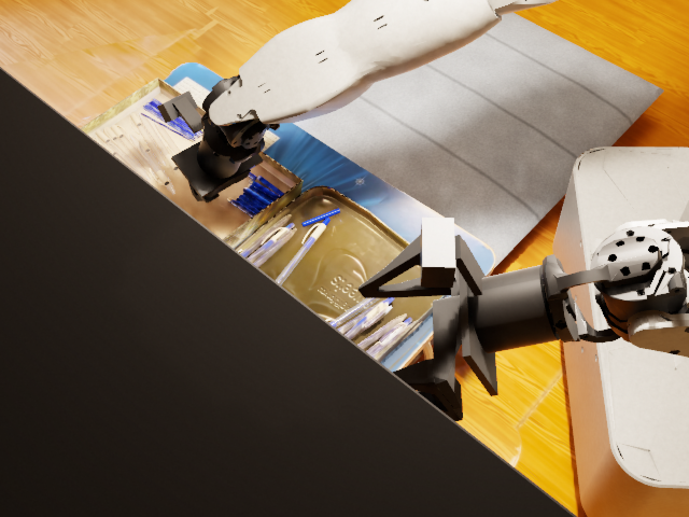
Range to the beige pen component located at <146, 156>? Around 121.3cm.
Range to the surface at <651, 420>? Around 96.0cm.
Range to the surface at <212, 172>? Around 107.0cm.
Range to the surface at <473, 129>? Around 145.5cm.
